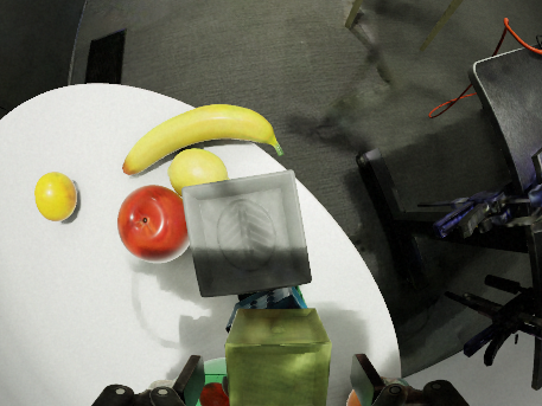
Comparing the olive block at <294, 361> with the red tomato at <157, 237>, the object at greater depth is the red tomato.
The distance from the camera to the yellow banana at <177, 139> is 250mm.
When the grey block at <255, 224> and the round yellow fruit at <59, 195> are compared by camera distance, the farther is the round yellow fruit.
